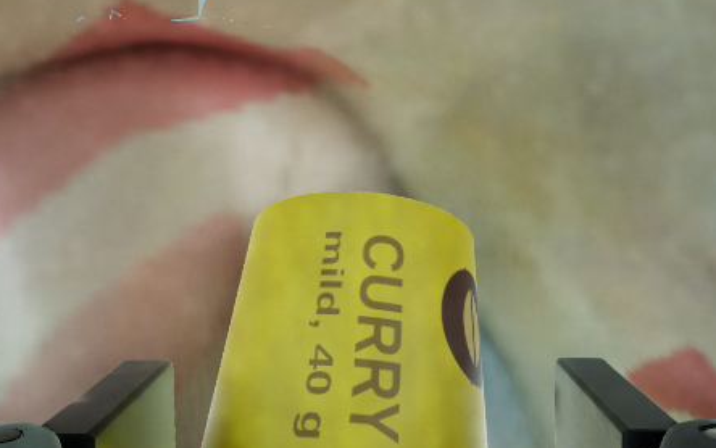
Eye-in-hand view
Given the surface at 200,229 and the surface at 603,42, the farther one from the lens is the surface at 200,229.
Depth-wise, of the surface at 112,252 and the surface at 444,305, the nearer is the surface at 444,305.
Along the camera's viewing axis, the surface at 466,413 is 126 millimetres out.
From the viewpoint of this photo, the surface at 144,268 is 160 millimetres away.
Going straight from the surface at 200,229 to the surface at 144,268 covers 12 millimetres.
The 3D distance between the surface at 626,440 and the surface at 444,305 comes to 41 millimetres.
